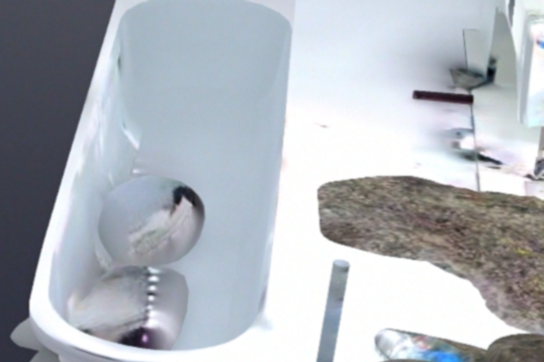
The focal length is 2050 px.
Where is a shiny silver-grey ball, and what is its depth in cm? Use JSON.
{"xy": [127, 233], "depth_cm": 274.5}
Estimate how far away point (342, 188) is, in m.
2.68
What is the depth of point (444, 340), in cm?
232.3
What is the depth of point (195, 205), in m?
2.81
